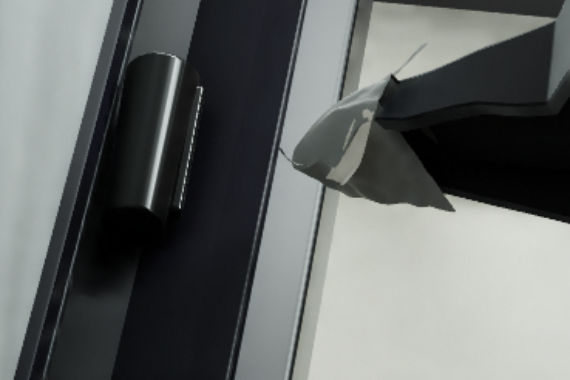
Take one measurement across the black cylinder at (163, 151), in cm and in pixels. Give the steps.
Real size: about 1.5 cm
Opposite edges: (114, 143), (192, 156)
Apparent size = sqrt((192 - 114)^2 + (156 - 143)^2) = 79 px
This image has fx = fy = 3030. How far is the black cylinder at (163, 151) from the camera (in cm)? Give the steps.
Depth = focal length * real size / apparent size = 3030 * 1.5 / 79 = 57.5 cm
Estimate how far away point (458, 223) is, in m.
1.416
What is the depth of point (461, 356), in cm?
136.3
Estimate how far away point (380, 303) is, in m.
1.383
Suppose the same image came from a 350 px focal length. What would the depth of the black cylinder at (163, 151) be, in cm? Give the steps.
Depth = focal length * real size / apparent size = 350 * 1.5 / 79 = 6.6 cm
